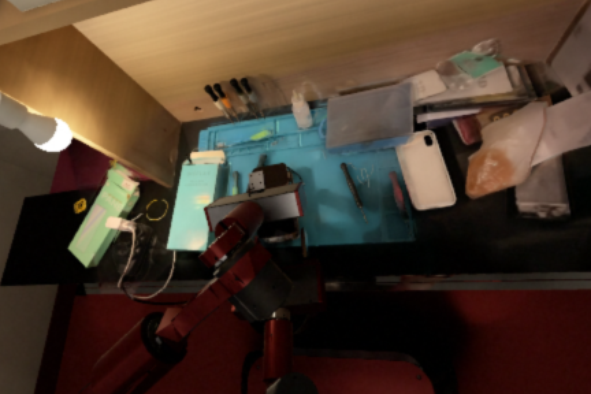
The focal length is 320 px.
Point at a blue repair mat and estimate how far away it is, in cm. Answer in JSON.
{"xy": [308, 151], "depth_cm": 72.4}
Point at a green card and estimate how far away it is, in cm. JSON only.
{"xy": [479, 67], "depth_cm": 62.5}
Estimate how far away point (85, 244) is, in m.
0.781
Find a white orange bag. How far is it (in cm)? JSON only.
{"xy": [504, 170], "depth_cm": 56.0}
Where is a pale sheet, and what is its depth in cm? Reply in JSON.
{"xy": [584, 115], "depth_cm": 54.5}
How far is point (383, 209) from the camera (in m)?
0.632
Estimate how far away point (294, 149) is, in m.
0.735
